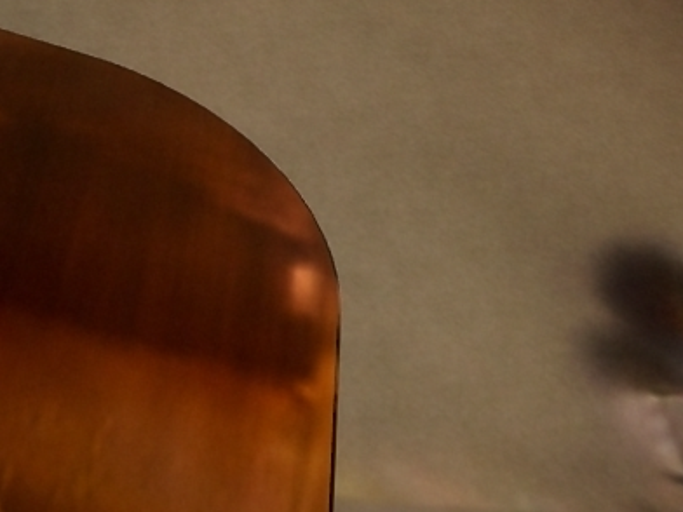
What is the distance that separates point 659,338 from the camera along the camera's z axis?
211.3 cm

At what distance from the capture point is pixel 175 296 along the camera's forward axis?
2.407 feet

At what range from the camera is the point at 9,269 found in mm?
710

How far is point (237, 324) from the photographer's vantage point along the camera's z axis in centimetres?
73.5

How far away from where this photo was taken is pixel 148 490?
649 millimetres

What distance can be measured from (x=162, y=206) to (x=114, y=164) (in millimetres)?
33

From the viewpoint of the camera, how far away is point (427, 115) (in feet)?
7.543

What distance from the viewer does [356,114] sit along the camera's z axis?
7.366ft

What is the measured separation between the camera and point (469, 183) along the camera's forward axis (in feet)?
7.271

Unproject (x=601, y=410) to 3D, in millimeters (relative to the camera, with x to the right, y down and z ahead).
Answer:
(295, 175, 1979)

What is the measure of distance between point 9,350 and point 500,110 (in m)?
1.747

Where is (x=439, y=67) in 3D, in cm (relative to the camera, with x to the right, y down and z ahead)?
(13.8, -26.8, 239.9)

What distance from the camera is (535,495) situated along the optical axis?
6.036ft

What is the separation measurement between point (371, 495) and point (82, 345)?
42.99 inches

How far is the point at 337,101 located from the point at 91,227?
4.985 ft

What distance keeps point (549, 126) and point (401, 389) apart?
2.080 ft

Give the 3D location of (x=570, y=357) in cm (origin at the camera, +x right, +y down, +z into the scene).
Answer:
(26.6, 11.9, 202.8)

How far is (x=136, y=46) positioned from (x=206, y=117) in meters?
1.382
